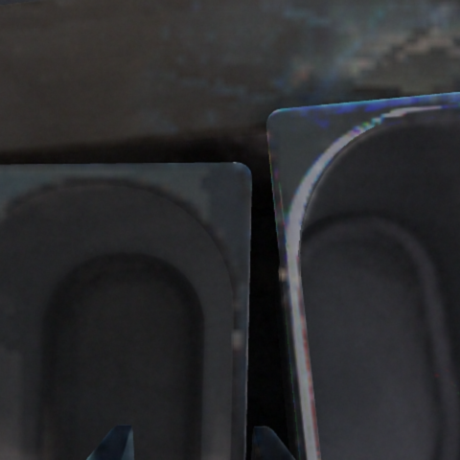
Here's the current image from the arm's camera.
[request] Looking through the wrist camera, do I go up or down to face the surface at <309, 6> head-on?
[reply] Up
[request] If the hand keeps moving straight where it points, how far until the fingertips are level with the surface at <62, 393>?
[reply] 5 inches
[request] Which way should the end effector shift to line up with the surface at <309, 6>, left or right?
[reply] Right
[request] Relative to my fingertips, how far to the side is the surface at <299, 415>?
[reply] Right 1 inch
[request] need to line the fingers up with the surface at <62, 393>, which way, left or right?
[reply] Left
[request] how far in front of the tool tip is the surface at <309, 6>, along the approach
[reply] 5 inches
[request] Would the gripper still be short of the surface at <299, 415> after advancing 4 inches in the direction it points?
[reply] No
